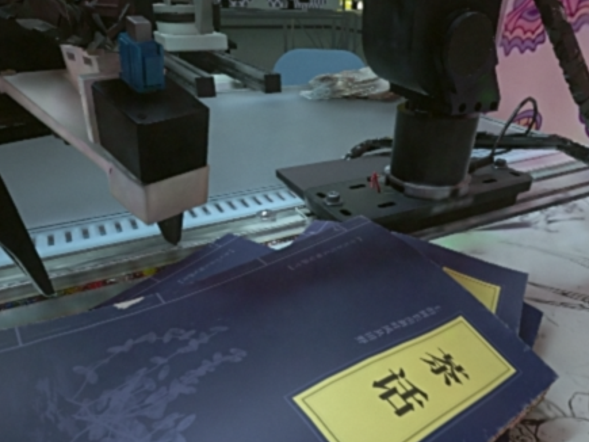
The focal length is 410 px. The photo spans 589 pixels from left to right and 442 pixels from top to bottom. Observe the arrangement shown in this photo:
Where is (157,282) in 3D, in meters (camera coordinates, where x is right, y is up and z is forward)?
(-0.077, -0.040, 0.244)

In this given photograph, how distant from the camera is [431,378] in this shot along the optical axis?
13.3 cm

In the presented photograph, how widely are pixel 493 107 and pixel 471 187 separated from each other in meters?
0.07

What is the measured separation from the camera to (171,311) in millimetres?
165

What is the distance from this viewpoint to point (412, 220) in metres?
0.31

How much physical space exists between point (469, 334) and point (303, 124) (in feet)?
1.50

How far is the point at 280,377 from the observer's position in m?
0.12

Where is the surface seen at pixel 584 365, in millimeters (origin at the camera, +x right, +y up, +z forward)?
(149, -74, 186)

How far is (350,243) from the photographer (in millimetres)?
207

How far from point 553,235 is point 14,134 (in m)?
0.35

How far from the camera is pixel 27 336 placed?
146 mm

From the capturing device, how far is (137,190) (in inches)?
6.58

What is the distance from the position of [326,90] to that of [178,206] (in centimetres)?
58.6

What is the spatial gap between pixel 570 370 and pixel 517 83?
530 mm

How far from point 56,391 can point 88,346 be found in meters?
0.02

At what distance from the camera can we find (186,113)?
0.16m

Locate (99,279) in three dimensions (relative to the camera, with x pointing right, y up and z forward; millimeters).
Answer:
(-119, -41, 267)

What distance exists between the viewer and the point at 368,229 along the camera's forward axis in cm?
21.8
